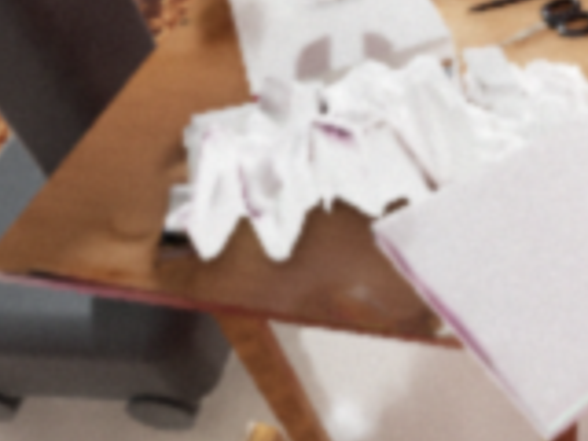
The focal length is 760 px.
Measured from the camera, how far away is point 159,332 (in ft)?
3.699

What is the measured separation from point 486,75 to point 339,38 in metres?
0.162

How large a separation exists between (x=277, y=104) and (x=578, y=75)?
0.263m

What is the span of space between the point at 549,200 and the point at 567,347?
0.112m

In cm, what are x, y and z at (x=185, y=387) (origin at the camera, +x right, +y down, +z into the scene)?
(-13.1, 22.9, 120.0)

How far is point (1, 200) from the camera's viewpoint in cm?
135.6

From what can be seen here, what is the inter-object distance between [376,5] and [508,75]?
185 mm

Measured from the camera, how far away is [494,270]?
1.562 ft

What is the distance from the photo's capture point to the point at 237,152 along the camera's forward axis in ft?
1.926

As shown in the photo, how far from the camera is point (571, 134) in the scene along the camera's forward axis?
534 millimetres

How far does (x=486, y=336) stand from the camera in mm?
450

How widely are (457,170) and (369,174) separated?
0.219 ft

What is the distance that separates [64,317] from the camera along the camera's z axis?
1175mm

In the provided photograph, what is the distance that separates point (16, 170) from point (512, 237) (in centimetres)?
106.7

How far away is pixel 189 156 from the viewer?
692mm

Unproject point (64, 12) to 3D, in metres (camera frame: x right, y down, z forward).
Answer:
(-0.240, -0.234, 0.930)

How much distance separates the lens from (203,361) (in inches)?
46.93

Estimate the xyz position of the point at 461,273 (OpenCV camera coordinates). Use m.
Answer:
(0.107, 0.035, 0.480)
